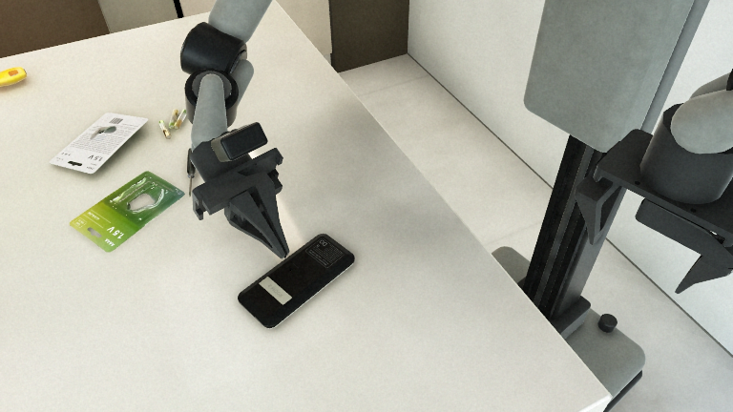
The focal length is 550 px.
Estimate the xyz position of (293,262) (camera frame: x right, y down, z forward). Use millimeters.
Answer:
(-81, 63, 614)

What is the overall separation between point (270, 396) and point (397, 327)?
0.465 feet

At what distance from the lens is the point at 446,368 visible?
1.754 ft

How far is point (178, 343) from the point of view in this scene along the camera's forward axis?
0.56 metres

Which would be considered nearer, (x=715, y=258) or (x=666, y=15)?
(x=715, y=258)

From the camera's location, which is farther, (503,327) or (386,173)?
(386,173)

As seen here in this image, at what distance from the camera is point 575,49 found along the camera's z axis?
0.76m

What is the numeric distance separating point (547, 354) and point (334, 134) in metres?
0.42

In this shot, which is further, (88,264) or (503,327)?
(88,264)

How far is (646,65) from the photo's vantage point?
2.318 ft

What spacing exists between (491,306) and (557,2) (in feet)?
1.43

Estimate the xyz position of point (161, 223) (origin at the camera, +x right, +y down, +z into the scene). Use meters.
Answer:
(-0.250, 0.022, 0.676)

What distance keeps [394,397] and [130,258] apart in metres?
0.34

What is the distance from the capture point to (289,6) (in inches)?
89.55

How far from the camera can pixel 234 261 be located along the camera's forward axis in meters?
0.63

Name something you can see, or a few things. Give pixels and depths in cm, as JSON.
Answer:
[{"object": "white battery blister pack", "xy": [100, 146], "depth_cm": 76.9}, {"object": "green battery blister pack", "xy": [100, 222], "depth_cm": 67.6}, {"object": "yellow handled screwdriver", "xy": [7, 75], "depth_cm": 88.3}, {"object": "black rounded slab", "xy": [288, 288], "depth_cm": 59.0}]

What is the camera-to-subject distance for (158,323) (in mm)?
576

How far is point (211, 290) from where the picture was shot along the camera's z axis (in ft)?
1.98
